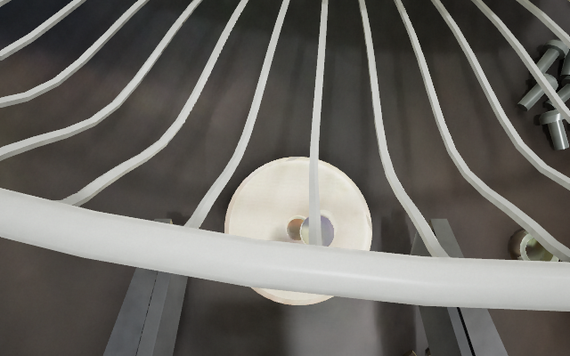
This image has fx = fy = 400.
Question: When you look at this photo, can you tell me which of the two, the short screw near 558,140 or the white wire fan guard near 110,230, is positioned farther away from the camera that took it? Tell me briefly.
Answer: The short screw.

Question: When you look at this photo, can you tell me which of the two, the surface at 297,206 or the surface at 136,52, is positioned farther away from the camera that took it? Tell me briefly.
Answer: The surface at 136,52.

Question: When you look at this photo, can you tell me which of the two, the surface at 322,278 or the surface at 476,235, is positioned farther away from the camera that took it? Tell me briefly.
Answer: The surface at 476,235.

Question: Depth reading at the surface at 402,68 in centimetres? Tell me briefly.
Answer: The surface at 402,68 sits about 13.2 centimetres away.

Question: the surface at 197,330 further than 5 centimetres from cam
Reply YES or NO.
Answer: YES.

Question: Where along the depth axis is the surface at 500,315, counting from the camera in centimetres? Tell me briefly.
Answer: It's about 11.7 centimetres away.

